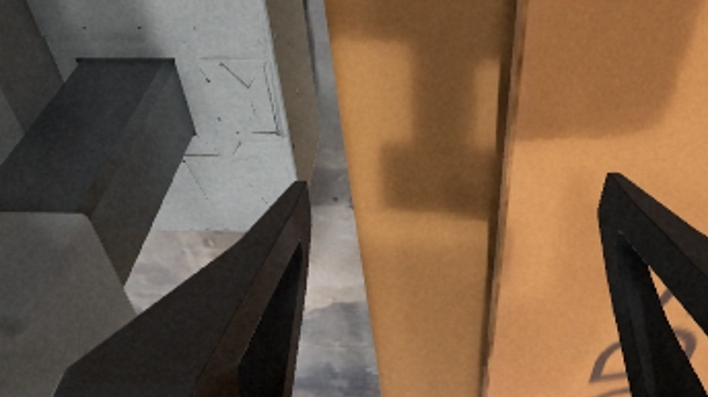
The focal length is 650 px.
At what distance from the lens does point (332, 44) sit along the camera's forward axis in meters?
0.199

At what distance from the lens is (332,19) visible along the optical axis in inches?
7.58

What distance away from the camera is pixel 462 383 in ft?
1.091

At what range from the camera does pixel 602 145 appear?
181 millimetres

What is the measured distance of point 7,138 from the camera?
0.754 meters

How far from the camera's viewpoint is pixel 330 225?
4.396 ft

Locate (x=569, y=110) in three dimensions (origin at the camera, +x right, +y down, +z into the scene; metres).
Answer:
(0.060, -0.024, 0.171)

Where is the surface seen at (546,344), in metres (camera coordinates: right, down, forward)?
(0.078, 0.058, 0.258)

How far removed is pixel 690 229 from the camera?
117mm

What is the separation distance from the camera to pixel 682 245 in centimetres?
11.1

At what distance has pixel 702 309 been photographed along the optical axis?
0.103 metres
